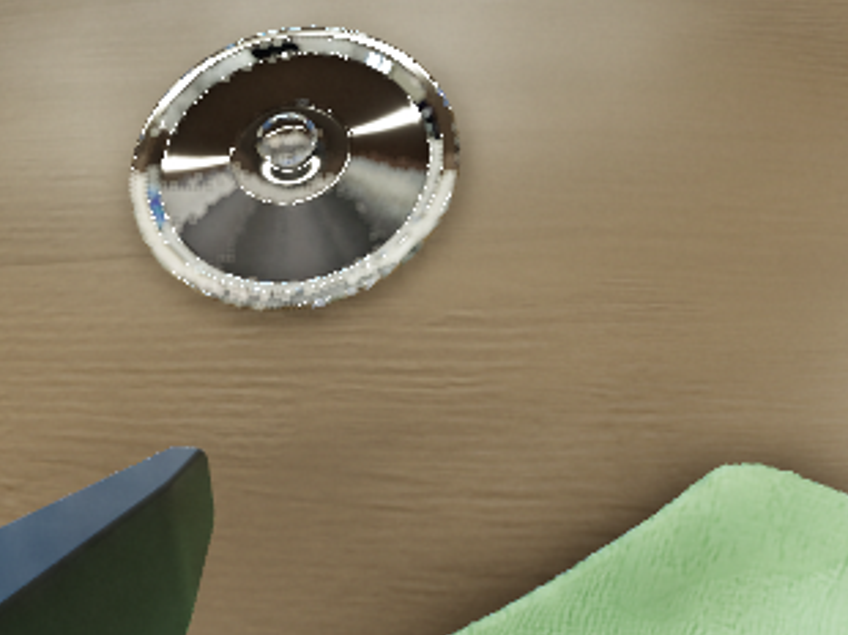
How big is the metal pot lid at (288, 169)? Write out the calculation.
True span ≈ 9.7 cm
Edge pixels: (131, 169), (459, 169)
Apparent span = 459 - 131 = 328 px
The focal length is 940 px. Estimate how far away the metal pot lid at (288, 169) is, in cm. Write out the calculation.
Distance = focal length · true span / apparent span = 940 · 9.7 / 328 = 27.8 cm
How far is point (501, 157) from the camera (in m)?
0.271
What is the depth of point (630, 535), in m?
0.211
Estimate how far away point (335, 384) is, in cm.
24.0
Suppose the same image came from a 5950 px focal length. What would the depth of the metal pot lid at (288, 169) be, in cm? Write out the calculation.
Distance = focal length · true span / apparent span = 5950 · 9.7 / 328 = 176.0 cm
